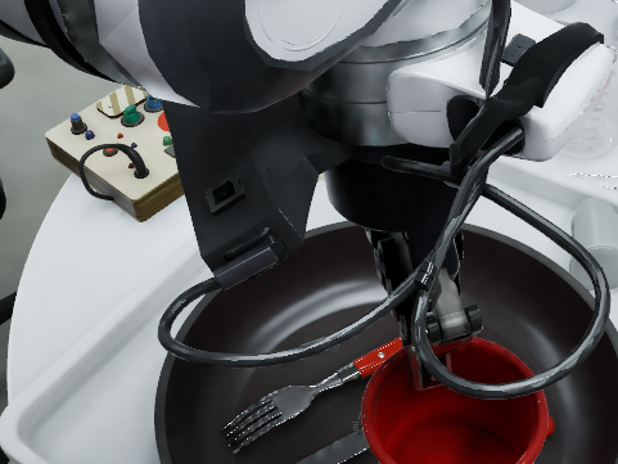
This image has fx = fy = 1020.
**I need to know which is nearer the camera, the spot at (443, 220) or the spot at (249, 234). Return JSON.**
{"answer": "spot at (249, 234)"}

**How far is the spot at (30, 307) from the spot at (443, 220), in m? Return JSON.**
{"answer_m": 0.498}

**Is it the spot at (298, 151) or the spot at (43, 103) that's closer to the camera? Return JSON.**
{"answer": "spot at (298, 151)"}

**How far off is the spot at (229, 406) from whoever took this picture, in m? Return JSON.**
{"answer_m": 0.740}

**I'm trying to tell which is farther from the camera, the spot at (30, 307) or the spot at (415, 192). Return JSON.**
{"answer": "spot at (30, 307)"}

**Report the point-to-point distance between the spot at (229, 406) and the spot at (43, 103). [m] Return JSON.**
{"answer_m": 1.722}

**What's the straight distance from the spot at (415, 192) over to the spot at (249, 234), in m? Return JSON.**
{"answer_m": 0.087}

